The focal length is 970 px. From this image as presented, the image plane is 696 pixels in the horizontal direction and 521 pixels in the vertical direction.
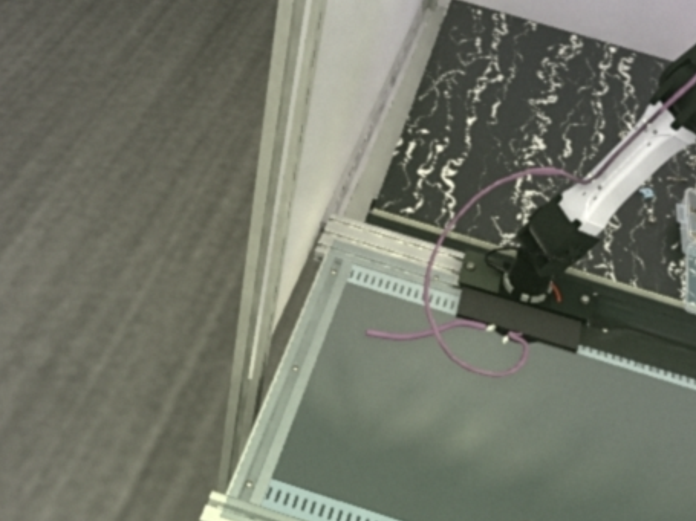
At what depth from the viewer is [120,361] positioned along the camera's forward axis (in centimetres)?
218.2

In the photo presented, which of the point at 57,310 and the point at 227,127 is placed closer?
the point at 57,310

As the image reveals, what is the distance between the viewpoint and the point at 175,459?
80.07 inches

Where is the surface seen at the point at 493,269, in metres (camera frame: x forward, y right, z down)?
(1.450, 0.218, 0.014)

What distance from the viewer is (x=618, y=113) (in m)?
1.831

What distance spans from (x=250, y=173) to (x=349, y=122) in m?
1.232

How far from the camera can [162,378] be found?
2.170 meters

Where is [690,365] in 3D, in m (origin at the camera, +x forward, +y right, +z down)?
(1.401, 0.497, 0.153)

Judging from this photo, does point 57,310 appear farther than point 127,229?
No

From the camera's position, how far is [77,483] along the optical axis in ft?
6.430

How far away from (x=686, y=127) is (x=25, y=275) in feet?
5.327

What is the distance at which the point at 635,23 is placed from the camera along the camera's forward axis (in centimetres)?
197.9

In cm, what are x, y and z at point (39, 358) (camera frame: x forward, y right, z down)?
(215.3, -68.5, 21.7)

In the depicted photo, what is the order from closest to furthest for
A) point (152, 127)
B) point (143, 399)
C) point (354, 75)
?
point (354, 75) < point (143, 399) < point (152, 127)

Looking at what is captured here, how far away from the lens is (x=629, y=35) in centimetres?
200.1

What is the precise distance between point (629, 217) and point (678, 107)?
1.297 feet

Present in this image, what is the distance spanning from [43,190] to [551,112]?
1374mm

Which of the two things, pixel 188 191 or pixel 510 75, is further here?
pixel 188 191

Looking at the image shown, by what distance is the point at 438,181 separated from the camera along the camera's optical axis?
160.8cm

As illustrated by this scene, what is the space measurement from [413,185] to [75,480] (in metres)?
0.946

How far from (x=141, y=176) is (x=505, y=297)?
4.771 feet

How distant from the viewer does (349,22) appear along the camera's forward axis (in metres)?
1.172

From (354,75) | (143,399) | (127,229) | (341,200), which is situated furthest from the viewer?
(127,229)
